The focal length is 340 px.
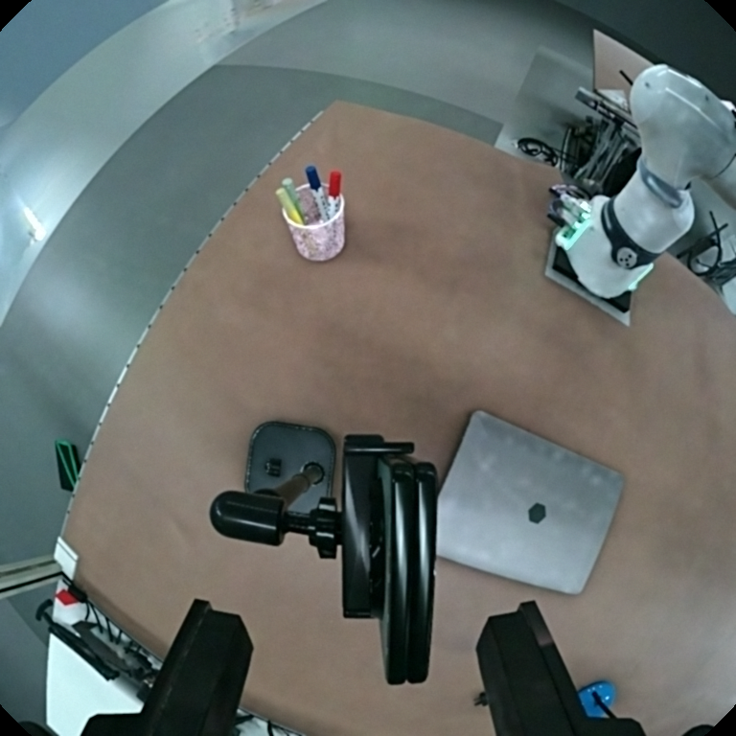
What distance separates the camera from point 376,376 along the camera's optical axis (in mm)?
493

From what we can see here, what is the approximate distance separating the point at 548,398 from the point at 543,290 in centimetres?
18.6

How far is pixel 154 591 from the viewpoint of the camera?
0.406 meters

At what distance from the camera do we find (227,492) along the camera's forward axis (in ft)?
0.466

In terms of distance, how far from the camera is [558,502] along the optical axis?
433 millimetres

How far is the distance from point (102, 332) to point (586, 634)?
6.425 ft

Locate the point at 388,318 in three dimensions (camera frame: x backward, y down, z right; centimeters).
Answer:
(-51.3, -7.4, 3.1)

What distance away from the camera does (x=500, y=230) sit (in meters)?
0.556

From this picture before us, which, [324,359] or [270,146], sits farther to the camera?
[270,146]

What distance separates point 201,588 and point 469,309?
611 millimetres

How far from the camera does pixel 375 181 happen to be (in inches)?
22.76

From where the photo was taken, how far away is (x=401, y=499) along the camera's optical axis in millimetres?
80

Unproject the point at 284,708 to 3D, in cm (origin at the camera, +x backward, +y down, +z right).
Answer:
(-36.0, 56.9, -14.0)

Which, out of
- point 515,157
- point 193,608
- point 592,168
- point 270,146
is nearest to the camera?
point 193,608

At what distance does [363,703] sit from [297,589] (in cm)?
24.7

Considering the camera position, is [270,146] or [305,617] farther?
[270,146]

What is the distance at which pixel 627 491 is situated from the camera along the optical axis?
0.448 metres
